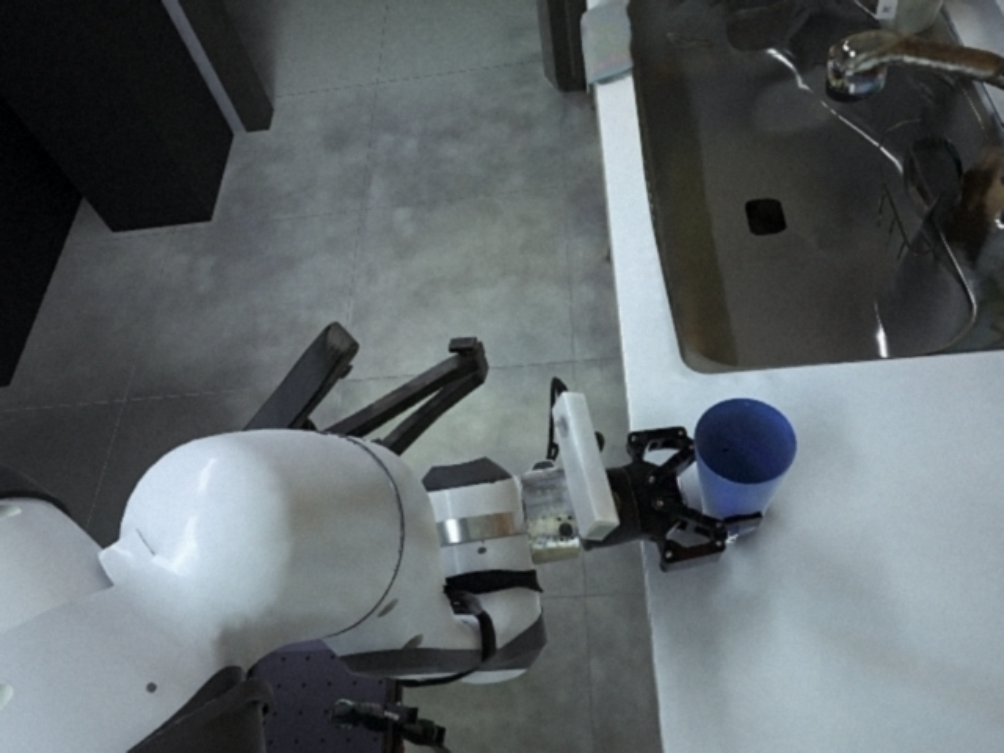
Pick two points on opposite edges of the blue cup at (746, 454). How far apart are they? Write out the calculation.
True size ≈ 10.6 cm
Edge pixels: (740, 398), (753, 512)
Size in the image = sqrt((753 - 740)^2 + (512 - 398)^2) = 115 px
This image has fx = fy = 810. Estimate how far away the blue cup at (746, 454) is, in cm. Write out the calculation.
Distance from the camera = focal length * true size / size in the image = 810 * 10.6 / 115 = 74.7 cm
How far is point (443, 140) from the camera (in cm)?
251.7
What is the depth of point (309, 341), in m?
2.161
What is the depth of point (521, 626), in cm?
63.4
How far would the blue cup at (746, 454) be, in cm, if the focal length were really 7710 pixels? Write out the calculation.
Distance from the camera = focal length * true size / size in the image = 7710 * 10.6 / 115 = 710.7 cm
